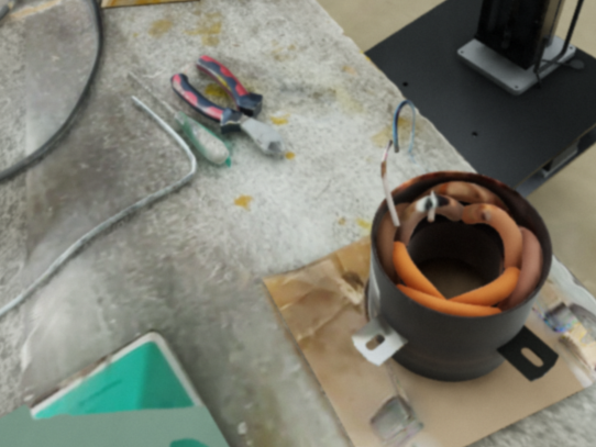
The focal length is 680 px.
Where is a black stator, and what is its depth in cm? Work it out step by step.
Location: (429, 201)
Edge pixels: (449, 382), (483, 174)
Size in the image = √((483 - 449)² + (382 - 174)²) = 211 px
Physical size ≈ 16.2 cm
Distance = focal length × physical size / size in the image = 680 × 16.2 / 211 = 52.2 cm
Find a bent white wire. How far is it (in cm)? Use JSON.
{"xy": [133, 99], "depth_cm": 77.5}
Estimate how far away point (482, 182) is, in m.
0.515
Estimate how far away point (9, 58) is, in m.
0.859
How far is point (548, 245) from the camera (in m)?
0.470
